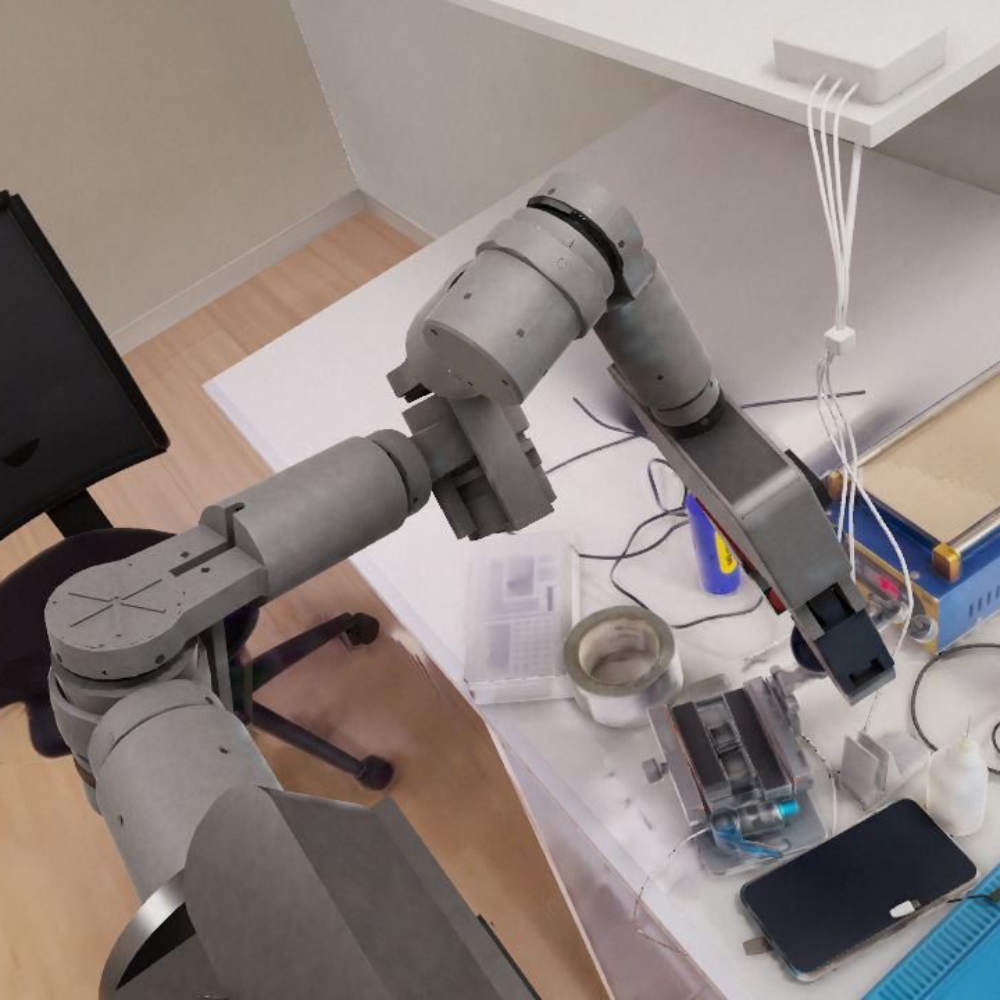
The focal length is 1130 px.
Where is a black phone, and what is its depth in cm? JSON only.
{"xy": [874, 875], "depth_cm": 88.1}
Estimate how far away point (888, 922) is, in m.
0.854
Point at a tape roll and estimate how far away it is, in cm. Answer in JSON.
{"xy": [592, 639], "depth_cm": 109.0}
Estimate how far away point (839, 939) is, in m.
0.856
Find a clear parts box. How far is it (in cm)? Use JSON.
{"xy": [540, 585], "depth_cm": 115.0}
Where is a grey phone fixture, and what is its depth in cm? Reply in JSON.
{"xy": [767, 778], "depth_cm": 91.2}
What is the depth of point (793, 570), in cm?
67.6
